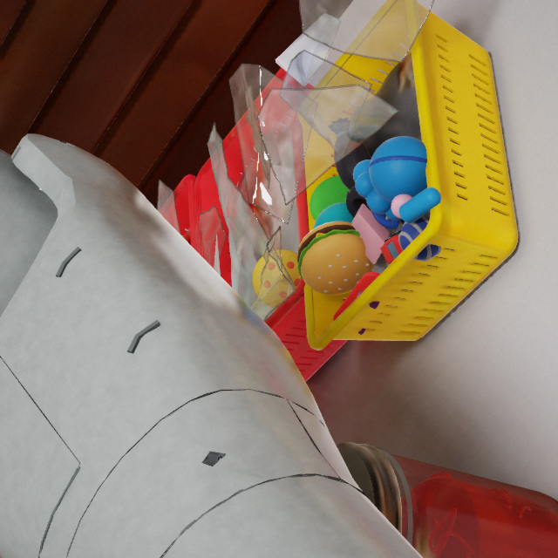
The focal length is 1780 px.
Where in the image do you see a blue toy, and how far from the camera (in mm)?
[395,180], 795 mm

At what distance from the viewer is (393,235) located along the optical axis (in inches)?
32.12

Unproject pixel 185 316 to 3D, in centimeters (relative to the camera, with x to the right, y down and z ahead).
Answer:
(-2.8, 1.1, 52.7)

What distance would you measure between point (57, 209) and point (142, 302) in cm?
10.8

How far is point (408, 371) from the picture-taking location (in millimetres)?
878

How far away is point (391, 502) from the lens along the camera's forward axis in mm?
671

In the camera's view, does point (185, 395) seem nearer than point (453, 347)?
Yes

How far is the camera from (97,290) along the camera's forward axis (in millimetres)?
539

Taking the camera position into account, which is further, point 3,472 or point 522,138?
point 522,138

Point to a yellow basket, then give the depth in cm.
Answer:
(500, 233), 80.8 cm

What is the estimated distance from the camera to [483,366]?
2.686ft

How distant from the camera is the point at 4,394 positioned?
548mm

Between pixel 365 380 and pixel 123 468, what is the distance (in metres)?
0.42

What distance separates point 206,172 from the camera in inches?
40.58

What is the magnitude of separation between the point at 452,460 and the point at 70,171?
0.29m

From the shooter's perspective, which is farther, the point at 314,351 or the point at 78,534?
the point at 314,351

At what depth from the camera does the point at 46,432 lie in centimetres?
52.7

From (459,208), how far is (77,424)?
1.051 ft

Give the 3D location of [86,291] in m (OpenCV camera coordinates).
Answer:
(-0.059, 0.004, 0.541)

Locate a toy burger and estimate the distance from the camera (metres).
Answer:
(330, 249), 0.839 metres
